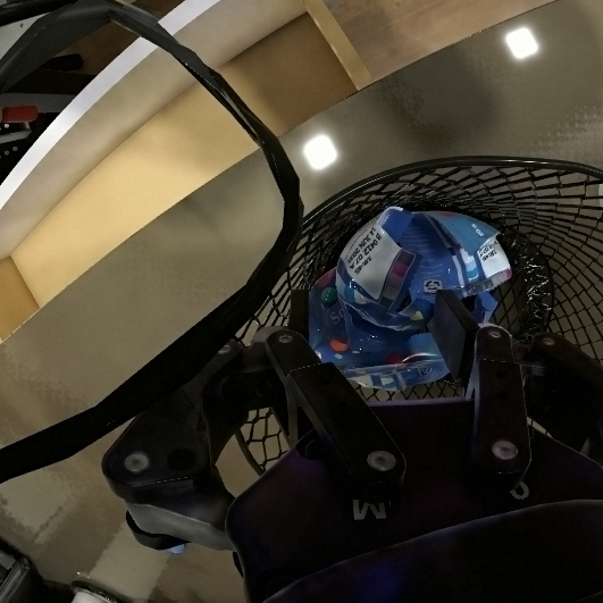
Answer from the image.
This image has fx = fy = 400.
(1) Is the target, pixel 80,253, left or right of where the fingers are?
Solution: left
(2) hmm, pixel 576,301... left of my hand or right?
Solution: right
